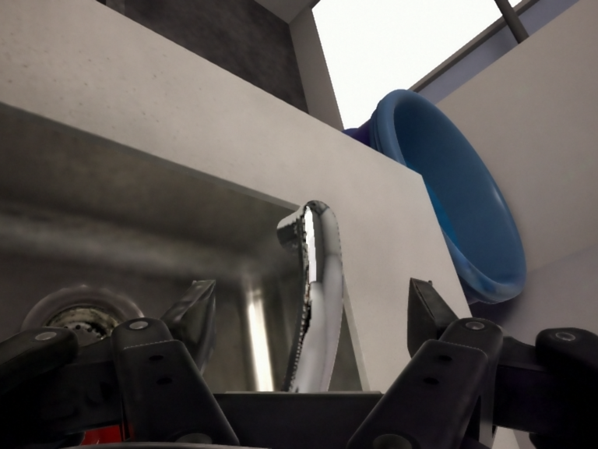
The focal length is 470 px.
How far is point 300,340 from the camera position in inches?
8.55

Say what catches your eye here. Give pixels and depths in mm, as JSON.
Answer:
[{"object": "faucet spout", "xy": [313, 358], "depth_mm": 218}]

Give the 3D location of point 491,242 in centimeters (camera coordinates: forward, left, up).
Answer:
(120.5, -50.4, -4.6)

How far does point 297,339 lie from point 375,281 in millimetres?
313

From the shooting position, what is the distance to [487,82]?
4.563ft

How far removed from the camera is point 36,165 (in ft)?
1.261

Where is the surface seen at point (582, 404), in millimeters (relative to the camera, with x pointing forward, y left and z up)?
(97, -60, -38)

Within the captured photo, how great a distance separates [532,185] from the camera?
1220mm

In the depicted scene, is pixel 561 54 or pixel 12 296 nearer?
pixel 12 296

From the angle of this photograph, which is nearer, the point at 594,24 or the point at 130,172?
the point at 130,172

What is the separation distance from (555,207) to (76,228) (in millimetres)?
1115

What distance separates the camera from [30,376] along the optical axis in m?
0.096

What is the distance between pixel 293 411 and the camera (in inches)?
3.09

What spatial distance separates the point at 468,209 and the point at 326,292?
1.150m

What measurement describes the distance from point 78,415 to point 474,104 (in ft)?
4.872

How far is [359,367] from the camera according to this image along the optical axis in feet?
1.461

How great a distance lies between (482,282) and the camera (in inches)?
34.81

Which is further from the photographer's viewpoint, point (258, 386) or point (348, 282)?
point (258, 386)
